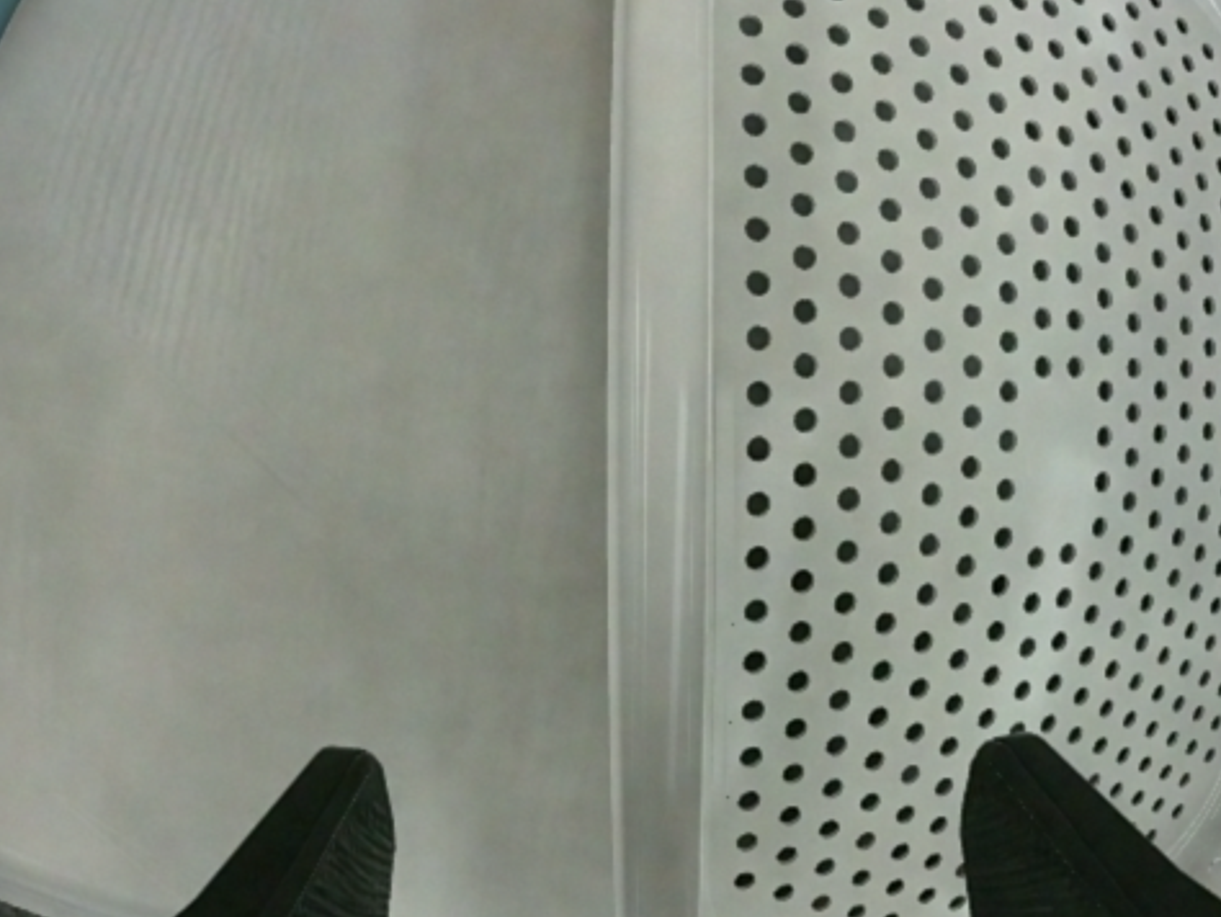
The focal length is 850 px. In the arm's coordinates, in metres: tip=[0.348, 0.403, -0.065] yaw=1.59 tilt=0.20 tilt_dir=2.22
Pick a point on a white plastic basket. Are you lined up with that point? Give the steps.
White plastic basket: at (665, 88)
Going straight down, the gripper lands at: (653, 802)
Error right in the image ≈ 0.001 m
Error up in the image ≈ 0.078 m
Image right, in the arm's axes = (cos(yaw), sin(yaw)) = (cos(1.59), sin(1.59)) = (-0.019, 1.000)
Image up, in the arm's axes = (-sin(yaw), cos(yaw)) = (-1.000, -0.019)
Move = error right * image right + error up * image up = 0.001 * (-0.019, 1.000) + 0.078 * (-1.000, -0.019) = (-0.078, 0.000) m
Goal = tip + move = (0.348, 0.403) + (-0.078, 0.000) = (0.270, 0.403) m
Distance to move = sqrt((-0.078)^2 + 0.000^2) = 0.078 m
Lined up (within 0.02 m)? 0.078 >= 0.02, so no
